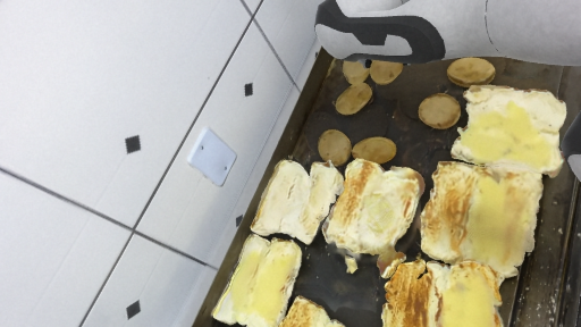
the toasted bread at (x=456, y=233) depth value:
62.6cm
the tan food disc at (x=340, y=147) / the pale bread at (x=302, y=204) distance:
15.0cm
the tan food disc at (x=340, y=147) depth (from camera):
82.7cm
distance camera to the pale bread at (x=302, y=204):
78.0cm
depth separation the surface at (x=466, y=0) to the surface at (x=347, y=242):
33.0cm
